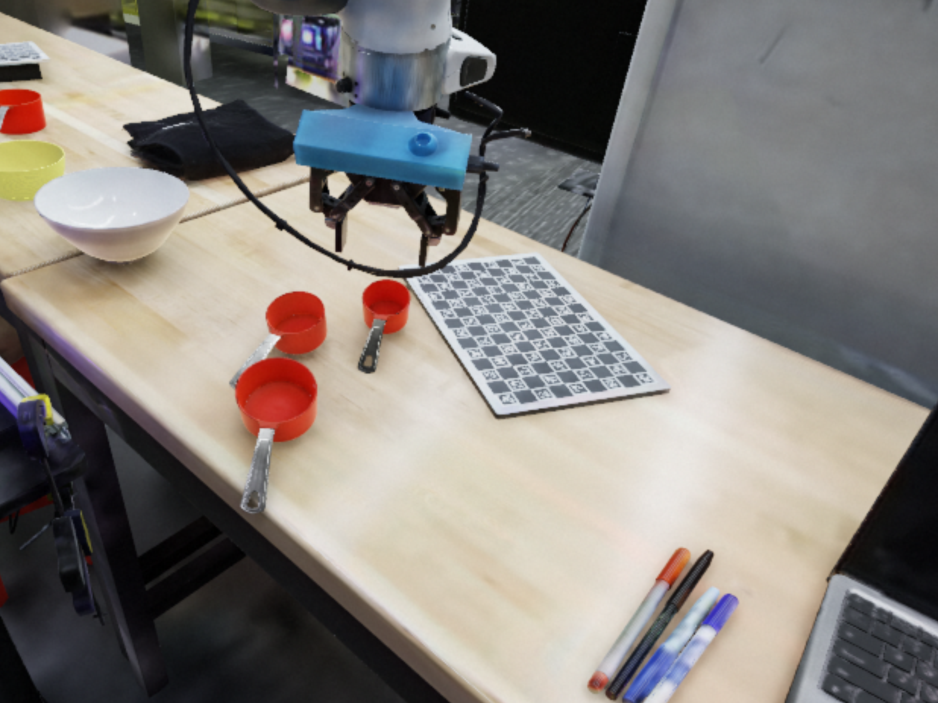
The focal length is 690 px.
[INFO] the white bowl at (88, 213) width estimate: 0.16 meters
[INFO] est. distance the red container at (273, 415) to the checkered board at (12, 66): 1.16 meters
[INFO] camera depth of the checkered board at (12, 66): 1.34 meters
